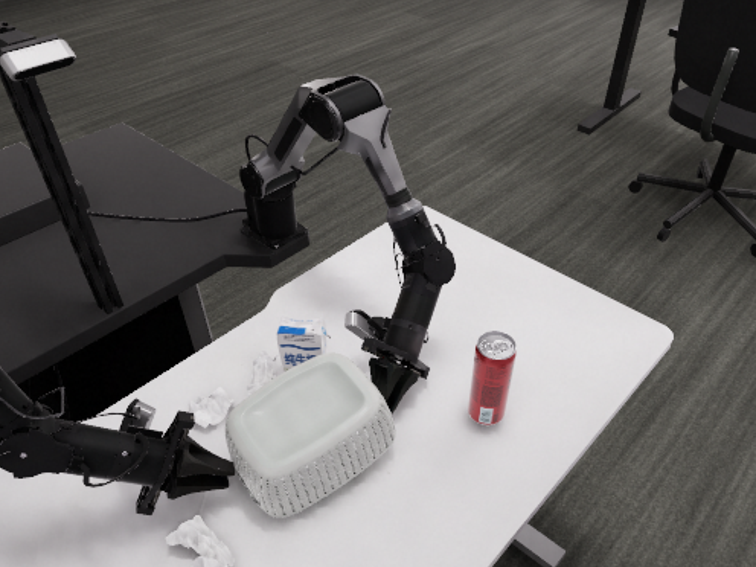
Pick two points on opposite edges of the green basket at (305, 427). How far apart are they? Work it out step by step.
Real span ~ 20.6 cm
Opposite edges: (239, 477), (375, 387)
Apparent span = sqrt((375 - 239)**2 + (477 - 387)**2) = 163 px
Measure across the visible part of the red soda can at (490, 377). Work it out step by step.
Real span ~ 5.2 cm
Opposite edges: (472, 374), (510, 381)
Apparent span = sqrt((510 - 472)**2 + (381 - 374)**2) = 39 px
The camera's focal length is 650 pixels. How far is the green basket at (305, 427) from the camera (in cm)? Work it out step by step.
Depth = focal length * real span / apparent span = 650 * 20.6 / 163 = 82.1 cm
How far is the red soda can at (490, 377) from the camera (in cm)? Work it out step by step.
Depth = focal length * real span / apparent span = 650 * 5.2 / 39 = 86.7 cm
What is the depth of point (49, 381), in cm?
117.6
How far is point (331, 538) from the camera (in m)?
0.818
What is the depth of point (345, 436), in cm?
79.8
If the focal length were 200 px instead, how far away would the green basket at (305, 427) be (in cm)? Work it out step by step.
Depth = focal length * real span / apparent span = 200 * 20.6 / 163 = 25.3 cm
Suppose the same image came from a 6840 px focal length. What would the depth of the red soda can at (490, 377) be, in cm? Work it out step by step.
Depth = focal length * real span / apparent span = 6840 * 5.2 / 39 = 912.0 cm
